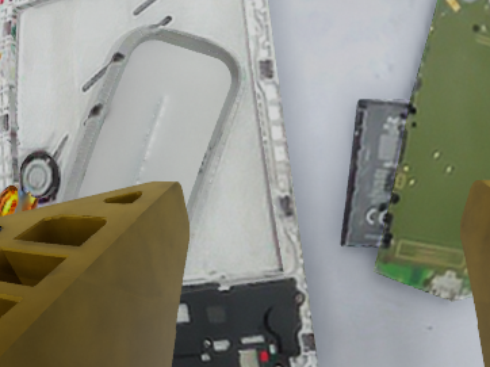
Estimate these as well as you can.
(1) What's the approach-axis offset to the grey white phone housing at pixel (x=115, y=77) from the fingertips, in millimeters?
Solution: 80
(2) Before grasping the grey white phone housing at pixel (x=115, y=77), does the gripper need to go left? (Y/N)
Solution: Y
(3) Is the gripper lined up with the black battery at pixel (x=371, y=146) to within 20 millimeters? (Y/N)
Solution: N
(4) Horizontally speaking, is the small round speaker at pixel (x=35, y=180) right of the tool tip? (Y/N)
Solution: N
(5) Tell me the sideways offset of pixel (x=446, y=114) relative to the end effector. Give it in millimeters. Positive means right.
Solution: 47
(6) The large green circuit board at pixel (x=451, y=145), left of the hand or right of it?
Solution: right
(7) Does pixel (x=242, y=286) lie on the left-hand or right-hand side of the gripper?
Solution: left
